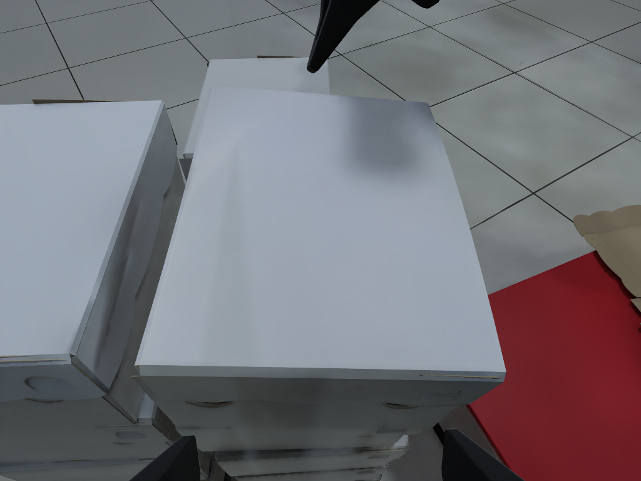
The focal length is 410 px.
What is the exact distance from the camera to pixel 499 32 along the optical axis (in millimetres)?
1504

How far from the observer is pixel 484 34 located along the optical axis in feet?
4.90

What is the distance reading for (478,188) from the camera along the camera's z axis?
976 millimetres

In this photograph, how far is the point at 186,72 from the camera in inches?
52.00

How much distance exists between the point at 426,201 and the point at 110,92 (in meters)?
1.35

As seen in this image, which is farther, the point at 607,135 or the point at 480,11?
the point at 480,11

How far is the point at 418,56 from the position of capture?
54.71 inches

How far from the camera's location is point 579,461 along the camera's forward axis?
1.340ft

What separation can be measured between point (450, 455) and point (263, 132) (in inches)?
5.58

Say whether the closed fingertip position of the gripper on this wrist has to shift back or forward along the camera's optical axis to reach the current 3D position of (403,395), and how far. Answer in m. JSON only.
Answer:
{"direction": "forward", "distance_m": 0.037}

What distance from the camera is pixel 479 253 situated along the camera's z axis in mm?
852

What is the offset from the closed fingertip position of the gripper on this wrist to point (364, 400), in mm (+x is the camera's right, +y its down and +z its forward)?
(15, 4, 42)

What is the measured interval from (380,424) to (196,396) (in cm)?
7.9

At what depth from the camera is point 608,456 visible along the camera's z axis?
1.350ft

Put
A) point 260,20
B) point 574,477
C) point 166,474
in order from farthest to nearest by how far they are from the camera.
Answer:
1. point 260,20
2. point 574,477
3. point 166,474

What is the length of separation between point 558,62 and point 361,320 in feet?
5.20

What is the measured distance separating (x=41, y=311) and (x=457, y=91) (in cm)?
131.9

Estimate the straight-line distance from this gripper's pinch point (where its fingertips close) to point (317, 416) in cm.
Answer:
6.3

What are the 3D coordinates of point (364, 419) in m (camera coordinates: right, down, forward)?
(0.017, 0.072, 0.164)

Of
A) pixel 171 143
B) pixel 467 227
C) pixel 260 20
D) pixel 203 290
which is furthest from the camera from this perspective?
pixel 260 20

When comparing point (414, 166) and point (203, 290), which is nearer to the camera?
point (203, 290)

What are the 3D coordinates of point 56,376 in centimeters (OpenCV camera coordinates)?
(-8.4, 4.3, 13.0)

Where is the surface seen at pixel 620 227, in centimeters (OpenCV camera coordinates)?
(44.2, -2.0, 60.3)

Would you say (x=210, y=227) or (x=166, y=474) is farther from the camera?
(x=210, y=227)

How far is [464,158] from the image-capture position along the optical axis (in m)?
1.05

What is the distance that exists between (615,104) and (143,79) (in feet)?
4.71

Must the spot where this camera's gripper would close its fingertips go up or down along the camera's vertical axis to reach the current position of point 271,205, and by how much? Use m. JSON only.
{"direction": "up", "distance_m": 0.065}
